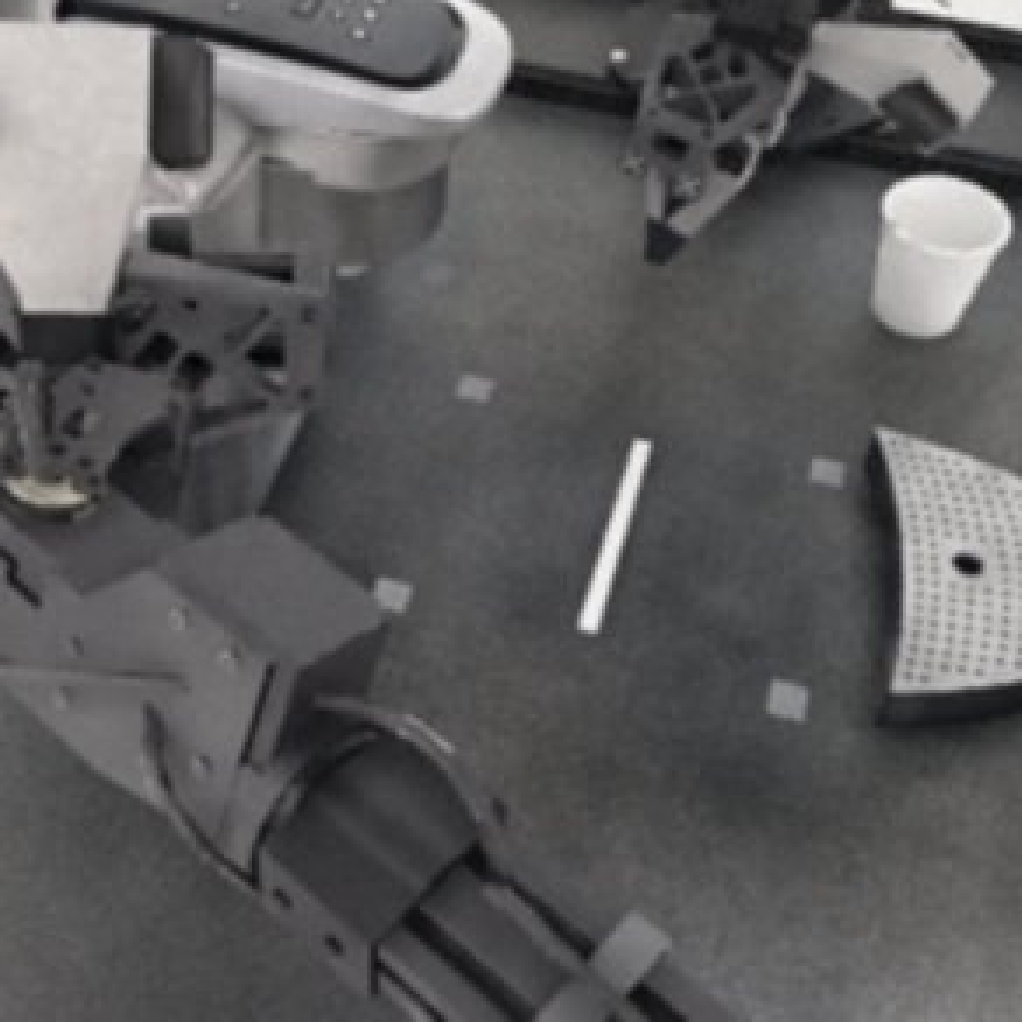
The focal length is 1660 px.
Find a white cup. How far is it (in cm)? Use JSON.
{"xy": [918, 285], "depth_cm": 103.5}
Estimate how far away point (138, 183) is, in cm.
44.3
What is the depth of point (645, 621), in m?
0.92
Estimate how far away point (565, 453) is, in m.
1.00
